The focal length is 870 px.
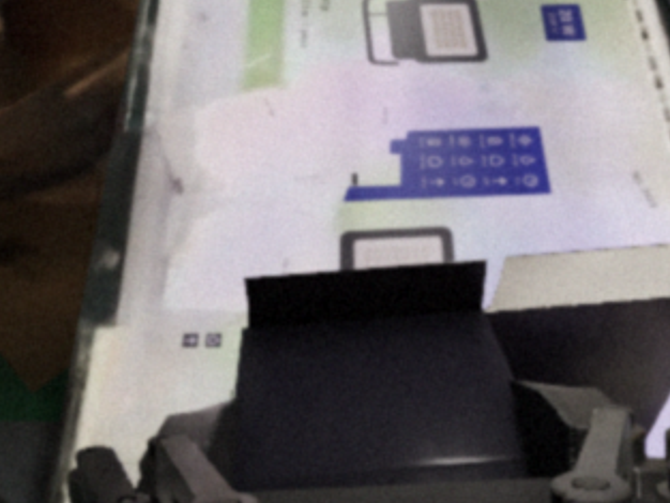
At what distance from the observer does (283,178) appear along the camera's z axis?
62.5 centimetres

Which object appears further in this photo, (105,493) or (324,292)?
(324,292)

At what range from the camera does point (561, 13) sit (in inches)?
27.89

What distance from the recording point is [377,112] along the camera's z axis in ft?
2.156

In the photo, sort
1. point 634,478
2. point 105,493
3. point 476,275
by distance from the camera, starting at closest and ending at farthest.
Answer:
point 105,493
point 634,478
point 476,275

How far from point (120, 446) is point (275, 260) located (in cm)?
15.8

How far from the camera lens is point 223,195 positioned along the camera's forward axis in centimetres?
61.9

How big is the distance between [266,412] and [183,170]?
0.429 m

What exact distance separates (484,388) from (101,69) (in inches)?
35.57

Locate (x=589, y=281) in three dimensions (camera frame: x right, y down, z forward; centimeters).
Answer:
(7.7, 0.9, 26.3)

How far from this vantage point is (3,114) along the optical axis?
3.300ft

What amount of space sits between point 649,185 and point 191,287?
0.326 meters

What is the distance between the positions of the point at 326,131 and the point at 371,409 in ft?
1.457

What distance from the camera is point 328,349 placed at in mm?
253

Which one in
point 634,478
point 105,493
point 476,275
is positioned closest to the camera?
point 105,493

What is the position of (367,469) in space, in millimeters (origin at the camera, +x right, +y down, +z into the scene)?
(7, 51, 203)

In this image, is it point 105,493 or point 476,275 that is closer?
point 105,493

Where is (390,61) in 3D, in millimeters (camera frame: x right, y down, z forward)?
(44, -150, 686)

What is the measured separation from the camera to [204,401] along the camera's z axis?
0.533 meters

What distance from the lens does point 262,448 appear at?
0.213 metres

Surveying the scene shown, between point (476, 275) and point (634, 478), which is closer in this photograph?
point (634, 478)

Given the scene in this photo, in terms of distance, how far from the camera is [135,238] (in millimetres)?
601

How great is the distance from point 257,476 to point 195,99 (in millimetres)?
505
